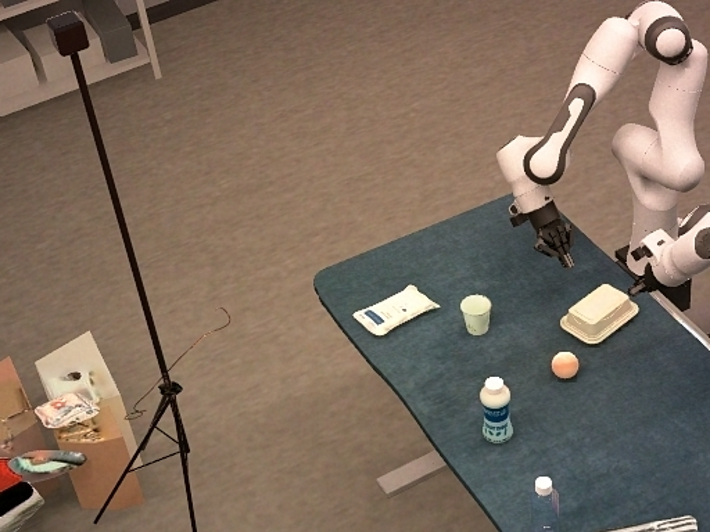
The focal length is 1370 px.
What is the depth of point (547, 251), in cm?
338.2
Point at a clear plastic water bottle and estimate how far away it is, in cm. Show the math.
Position in the image: (542, 509)
Opposite edges: (531, 509), (558, 509)
Apparent size = 558 − 531 = 27 px
Actual size ≈ 5.7 cm
Distance from the camera = focal length × actual size / apparent size = 1370 × 5.7 / 27 = 289.2 cm
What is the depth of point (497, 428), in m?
3.149
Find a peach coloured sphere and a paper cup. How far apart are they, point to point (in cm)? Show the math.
Peach coloured sphere: at (566, 369), depth ≈ 327.0 cm
Paper cup: at (480, 308), depth ≈ 347.8 cm
Offset in the image plane ≈ 23.2 cm
Depth offset = 347.8 − 327.0 = 20.8 cm
Total distance = √(offset in the image plane² + depth offset²) = √(23.2² + 20.8²) = 31.2 cm
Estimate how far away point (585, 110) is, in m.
3.204
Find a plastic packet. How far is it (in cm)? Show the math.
Position in the image: (372, 316)
Opposite edges: (364, 325), (425, 295)
Apparent size = √((425 − 364)² + (325 − 295)²) = 68 px
Actual size ≈ 18.4 cm
Distance from the camera = focal length × actual size / apparent size = 1370 × 18.4 / 68 = 370.7 cm
